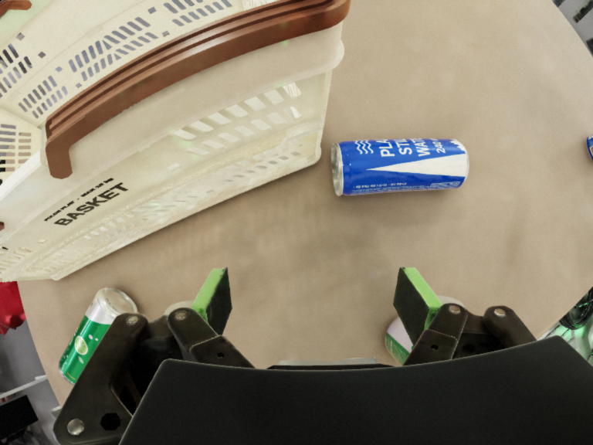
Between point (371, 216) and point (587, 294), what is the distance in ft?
1.937

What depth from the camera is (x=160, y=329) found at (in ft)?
0.301

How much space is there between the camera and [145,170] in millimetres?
166

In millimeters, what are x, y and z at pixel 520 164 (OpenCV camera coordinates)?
(291, -75, 291)

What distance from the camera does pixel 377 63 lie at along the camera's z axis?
0.310m

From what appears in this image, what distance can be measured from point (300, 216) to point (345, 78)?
17.4 cm

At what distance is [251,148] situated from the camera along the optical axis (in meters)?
0.195

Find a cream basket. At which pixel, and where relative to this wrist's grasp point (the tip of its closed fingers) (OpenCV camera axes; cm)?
[167,154], offset (-8.8, -7.0, 0.9)

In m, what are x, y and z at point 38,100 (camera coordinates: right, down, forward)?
(-0.361, -0.170, 0.262)

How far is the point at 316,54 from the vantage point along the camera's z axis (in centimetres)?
11.6

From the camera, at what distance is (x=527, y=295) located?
27.2 cm

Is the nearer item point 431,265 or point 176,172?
point 176,172

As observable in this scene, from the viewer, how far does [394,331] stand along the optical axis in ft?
0.818

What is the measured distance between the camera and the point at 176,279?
286mm

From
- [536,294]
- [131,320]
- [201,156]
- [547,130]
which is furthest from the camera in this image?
[547,130]

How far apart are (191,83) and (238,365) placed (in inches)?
4.12

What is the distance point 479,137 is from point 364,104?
0.500ft

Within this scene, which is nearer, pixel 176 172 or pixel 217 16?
pixel 176 172
